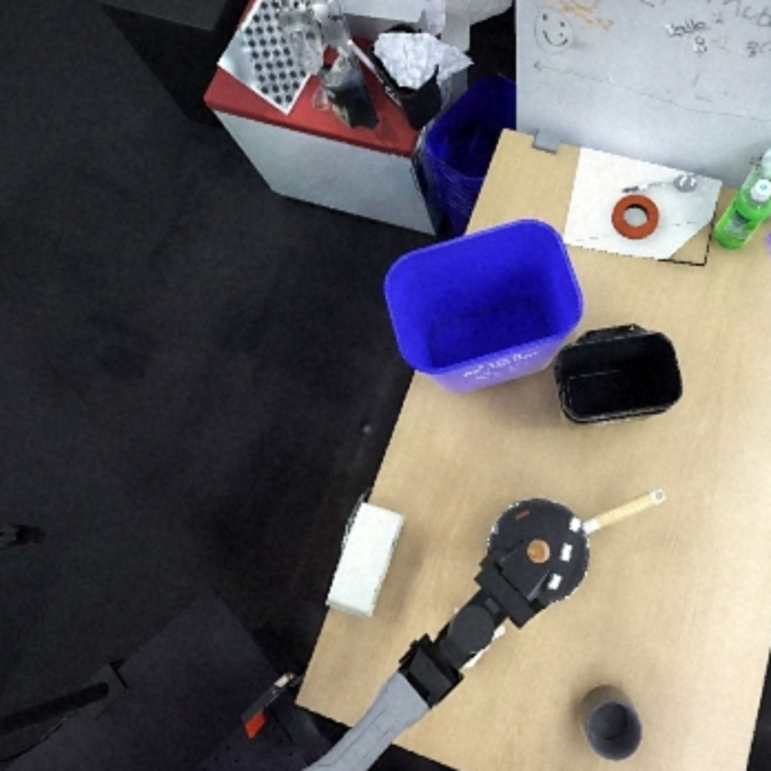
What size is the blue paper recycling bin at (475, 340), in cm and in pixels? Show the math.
Actual span: about 29.0 cm
Edge pixels: (396, 334), (578, 280)
Span in pixels = sqrt((578 - 396)^2 + (334 - 280)^2) = 190 px
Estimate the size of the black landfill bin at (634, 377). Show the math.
Actual span: about 19.5 cm
Edge pixels: (558, 379), (677, 362)
Span in pixels = sqrt((677 - 558)^2 + (379 - 362)^2) = 120 px
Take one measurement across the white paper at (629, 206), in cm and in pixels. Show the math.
Actual span: about 27.7 cm
Edge pixels: (571, 195), (708, 223)
Span in pixels = sqrt((708 - 571)^2 + (223 - 195)^2) = 140 px
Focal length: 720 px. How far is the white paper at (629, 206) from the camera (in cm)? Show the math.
Distance from the camera = focal length * actual span / span in pixels = 720 * 27.7 / 140 = 142.5 cm
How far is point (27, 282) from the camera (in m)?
2.327
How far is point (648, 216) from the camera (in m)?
1.435
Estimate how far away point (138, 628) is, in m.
1.992
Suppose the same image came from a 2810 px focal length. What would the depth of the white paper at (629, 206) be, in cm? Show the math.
Distance from the camera = focal length * actual span / span in pixels = 2810 * 27.7 / 140 = 556.0 cm
